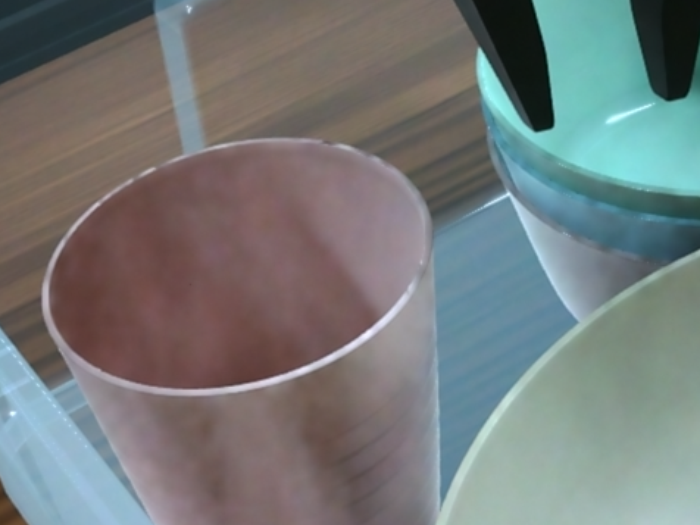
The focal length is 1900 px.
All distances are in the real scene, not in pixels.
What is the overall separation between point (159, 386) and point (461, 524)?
0.099 m

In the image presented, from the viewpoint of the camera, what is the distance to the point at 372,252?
39.8 centimetres

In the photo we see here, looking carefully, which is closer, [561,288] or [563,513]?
[563,513]

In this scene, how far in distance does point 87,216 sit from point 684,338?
12.2cm

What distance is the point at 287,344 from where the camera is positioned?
16.63 inches

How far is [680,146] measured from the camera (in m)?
0.473

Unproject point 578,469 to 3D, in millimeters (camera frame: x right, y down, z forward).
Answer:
(44, 40, 365)

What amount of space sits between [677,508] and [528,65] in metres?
0.101

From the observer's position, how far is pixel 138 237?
0.396 metres

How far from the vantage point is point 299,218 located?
40.3 cm

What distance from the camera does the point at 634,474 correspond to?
373 millimetres

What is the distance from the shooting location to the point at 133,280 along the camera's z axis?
0.398m

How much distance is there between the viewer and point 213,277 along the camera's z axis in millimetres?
410

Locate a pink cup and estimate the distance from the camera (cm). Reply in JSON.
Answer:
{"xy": [286, 341], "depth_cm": 42.2}

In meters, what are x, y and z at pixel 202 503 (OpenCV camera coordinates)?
(-0.028, 0.046, 0.364)

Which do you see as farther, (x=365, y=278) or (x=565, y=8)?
(x=565, y=8)

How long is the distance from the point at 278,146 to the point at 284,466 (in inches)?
2.92

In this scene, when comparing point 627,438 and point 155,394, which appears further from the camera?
point 627,438
